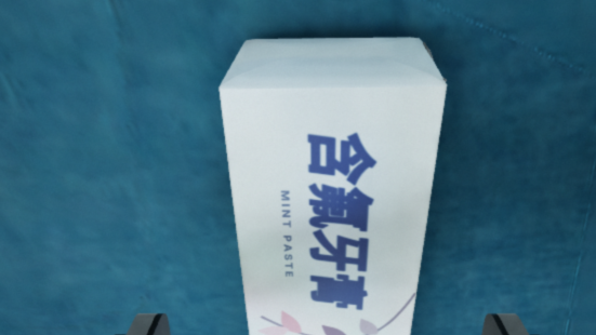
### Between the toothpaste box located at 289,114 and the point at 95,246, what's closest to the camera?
toothpaste box located at 289,114

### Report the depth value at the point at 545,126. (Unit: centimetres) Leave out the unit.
16

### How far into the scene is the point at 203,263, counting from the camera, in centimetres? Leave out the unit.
20

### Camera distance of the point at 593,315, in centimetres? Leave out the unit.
21

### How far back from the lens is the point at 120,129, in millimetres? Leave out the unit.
166

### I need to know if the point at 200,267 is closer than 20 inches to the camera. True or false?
true

